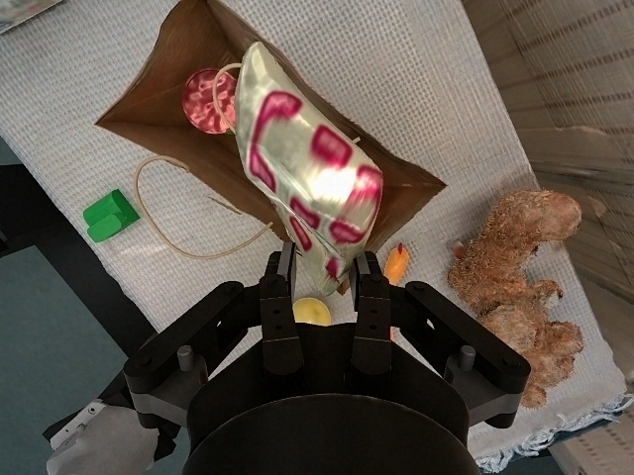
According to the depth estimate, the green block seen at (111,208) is 578 millimeters from the camera.
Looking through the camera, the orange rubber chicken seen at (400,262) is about 596 millimeters away.
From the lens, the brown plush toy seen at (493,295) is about 542 millimeters away.
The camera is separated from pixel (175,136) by 440 millimeters.
